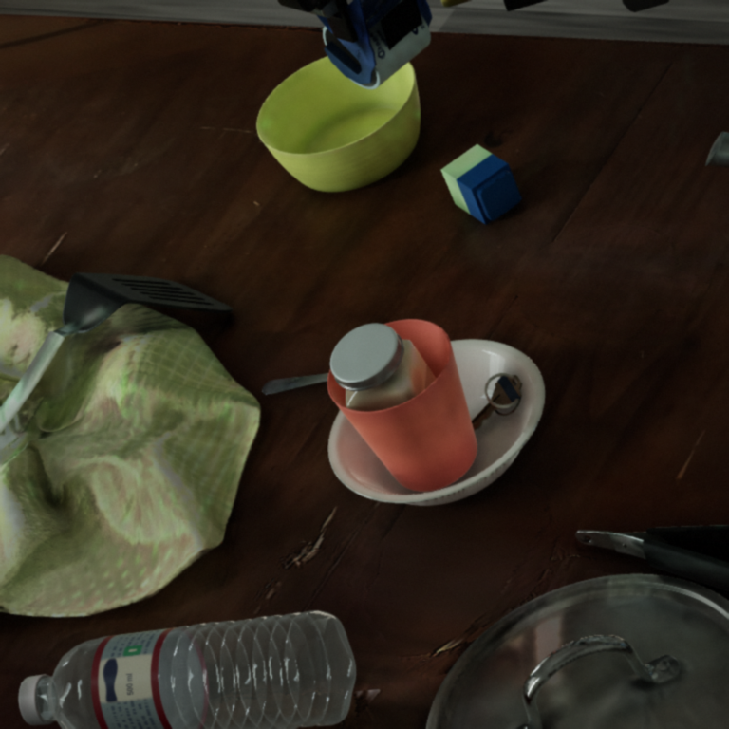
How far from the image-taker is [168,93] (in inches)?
78.87

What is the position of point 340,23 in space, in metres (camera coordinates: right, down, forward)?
(-0.016, -0.222, 1.673)

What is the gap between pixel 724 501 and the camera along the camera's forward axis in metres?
1.47

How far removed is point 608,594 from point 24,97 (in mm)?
835

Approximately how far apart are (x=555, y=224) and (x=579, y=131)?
0.322ft

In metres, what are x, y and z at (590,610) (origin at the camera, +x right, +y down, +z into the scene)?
(0.126, 0.137, 1.430)

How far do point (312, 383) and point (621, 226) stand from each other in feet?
0.74

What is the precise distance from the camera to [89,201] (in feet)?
6.33

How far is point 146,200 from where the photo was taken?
190.3 cm

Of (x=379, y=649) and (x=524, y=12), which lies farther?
(x=524, y=12)

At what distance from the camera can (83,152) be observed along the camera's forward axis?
1.98 metres

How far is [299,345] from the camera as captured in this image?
1.71 m

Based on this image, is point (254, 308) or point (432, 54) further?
point (432, 54)

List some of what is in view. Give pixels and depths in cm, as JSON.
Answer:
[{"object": "spatula", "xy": [89, 298], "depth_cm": 172.4}, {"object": "yellow bowl", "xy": [335, 127], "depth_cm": 188.0}, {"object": "orange cup", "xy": [415, 438], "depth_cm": 151.1}]

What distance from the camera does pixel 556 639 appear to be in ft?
4.66

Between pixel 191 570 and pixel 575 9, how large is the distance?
5.972ft

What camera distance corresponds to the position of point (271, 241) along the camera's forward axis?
5.935ft

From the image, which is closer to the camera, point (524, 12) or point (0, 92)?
point (0, 92)
